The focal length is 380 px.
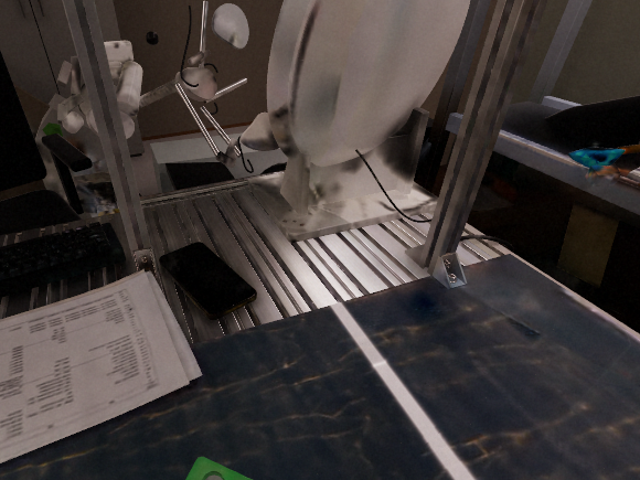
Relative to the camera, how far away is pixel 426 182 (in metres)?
1.704

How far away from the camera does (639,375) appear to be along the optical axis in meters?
0.473

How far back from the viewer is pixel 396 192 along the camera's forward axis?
2.516 ft

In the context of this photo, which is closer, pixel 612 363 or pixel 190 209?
pixel 612 363

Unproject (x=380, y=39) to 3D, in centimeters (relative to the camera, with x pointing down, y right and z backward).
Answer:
(-23.5, 6.1, -51.8)

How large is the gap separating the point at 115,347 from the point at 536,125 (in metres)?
1.576

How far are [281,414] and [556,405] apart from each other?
0.900ft

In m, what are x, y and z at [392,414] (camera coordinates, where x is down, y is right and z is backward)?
(0.178, 0.067, -0.390)

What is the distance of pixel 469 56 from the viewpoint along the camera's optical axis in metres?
1.475

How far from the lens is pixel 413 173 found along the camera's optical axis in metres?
0.731

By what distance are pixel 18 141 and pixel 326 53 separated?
1.185m

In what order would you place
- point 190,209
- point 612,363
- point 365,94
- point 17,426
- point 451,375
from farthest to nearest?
point 190,209 → point 365,94 → point 612,363 → point 451,375 → point 17,426

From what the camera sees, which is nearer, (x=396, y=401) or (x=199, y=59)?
(x=396, y=401)

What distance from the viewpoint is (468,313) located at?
20.77 inches

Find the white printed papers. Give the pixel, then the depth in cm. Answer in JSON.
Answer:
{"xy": [86, 383], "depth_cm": 35.8}

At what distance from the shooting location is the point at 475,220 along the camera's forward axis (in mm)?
1610

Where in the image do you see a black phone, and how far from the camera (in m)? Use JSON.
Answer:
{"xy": [208, 279], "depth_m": 0.516}

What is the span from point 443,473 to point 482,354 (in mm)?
162

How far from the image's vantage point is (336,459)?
1.119 ft
